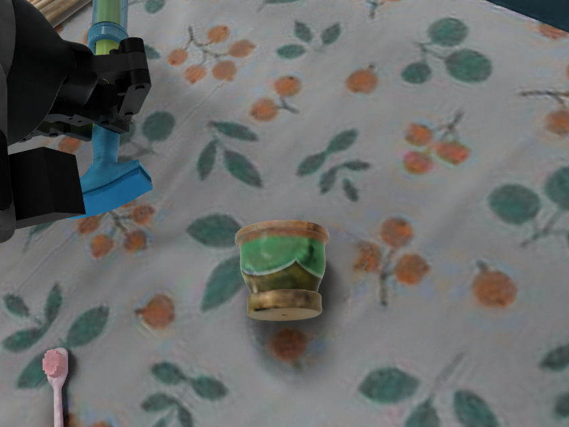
Give me the depth of the spot at pixel (38,131). No need to be exact. Answer: 33 cm
dist the pink toothbrush located at (55,374) to the spot at pixel (38,131)? No need to be exact. Answer: 17 cm
Please tell me whether the spot at pixel (32,15) or the pink toothbrush located at (55,374) is farther from the camera. Answer: the pink toothbrush located at (55,374)
The spot at pixel (178,314) and the spot at pixel (387,130): distance? No need to be exact. Answer: 21 cm
